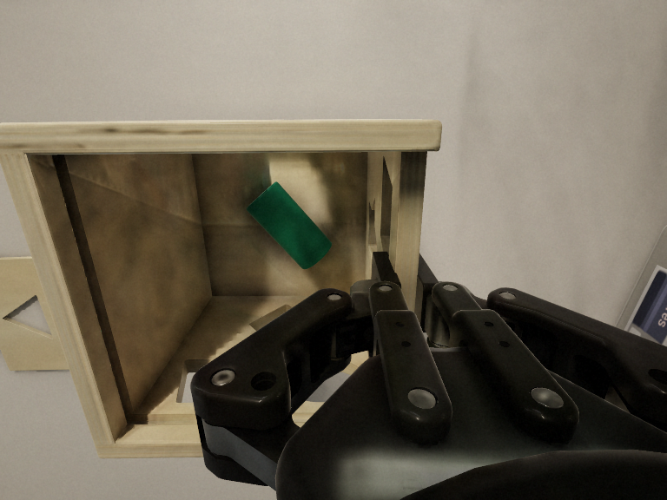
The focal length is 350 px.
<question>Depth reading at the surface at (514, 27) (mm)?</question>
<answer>262 millimetres.</answer>
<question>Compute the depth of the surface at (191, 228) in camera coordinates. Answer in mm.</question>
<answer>240 millimetres.</answer>
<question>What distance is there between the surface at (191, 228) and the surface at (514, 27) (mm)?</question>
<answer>277 millimetres.</answer>
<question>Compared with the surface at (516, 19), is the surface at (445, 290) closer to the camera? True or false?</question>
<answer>True.</answer>
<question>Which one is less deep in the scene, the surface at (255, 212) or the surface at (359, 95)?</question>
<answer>The surface at (255, 212).</answer>
